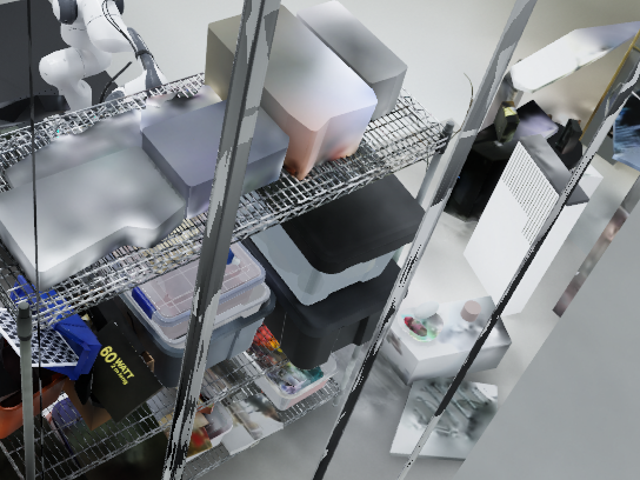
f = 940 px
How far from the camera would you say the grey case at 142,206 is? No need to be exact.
The camera is 7 ft from the grey case at 142,206.

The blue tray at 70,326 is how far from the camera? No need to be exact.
9 ft or so.

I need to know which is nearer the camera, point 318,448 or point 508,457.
Point 508,457 is nearer the lens.

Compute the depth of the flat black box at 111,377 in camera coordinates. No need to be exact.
Roughly 9 ft from the viewpoint.

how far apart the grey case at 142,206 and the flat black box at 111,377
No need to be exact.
It's about 2 ft.

